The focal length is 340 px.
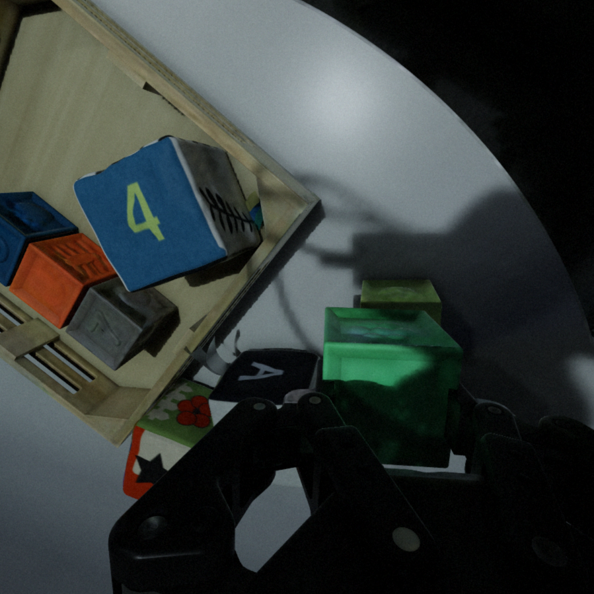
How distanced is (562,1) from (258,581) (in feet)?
3.772

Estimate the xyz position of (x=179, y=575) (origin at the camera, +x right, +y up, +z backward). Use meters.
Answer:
(-0.022, -0.052, -0.064)

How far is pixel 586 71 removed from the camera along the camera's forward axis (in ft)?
2.489

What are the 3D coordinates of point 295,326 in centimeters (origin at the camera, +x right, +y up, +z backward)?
(-0.1, -2.6, -31.0)

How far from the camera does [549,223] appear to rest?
2.889ft

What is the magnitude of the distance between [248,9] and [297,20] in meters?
0.036

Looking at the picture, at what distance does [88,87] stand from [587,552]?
375mm

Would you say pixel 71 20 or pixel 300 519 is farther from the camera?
pixel 300 519

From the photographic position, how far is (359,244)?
0.894 feet

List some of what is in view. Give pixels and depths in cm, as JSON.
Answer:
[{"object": "grey block", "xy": [107, 319], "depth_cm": 28.3}, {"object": "square toy", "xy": [158, 228], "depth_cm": 21.1}]

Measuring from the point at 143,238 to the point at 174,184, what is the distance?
4.3 centimetres

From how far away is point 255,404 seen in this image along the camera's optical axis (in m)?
0.113

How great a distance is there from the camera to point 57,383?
335 millimetres

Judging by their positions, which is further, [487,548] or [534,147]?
[534,147]

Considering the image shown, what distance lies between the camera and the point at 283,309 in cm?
30.7

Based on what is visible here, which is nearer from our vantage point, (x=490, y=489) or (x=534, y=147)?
(x=490, y=489)

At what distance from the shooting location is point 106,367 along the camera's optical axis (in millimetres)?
368

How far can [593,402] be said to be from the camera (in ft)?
0.903
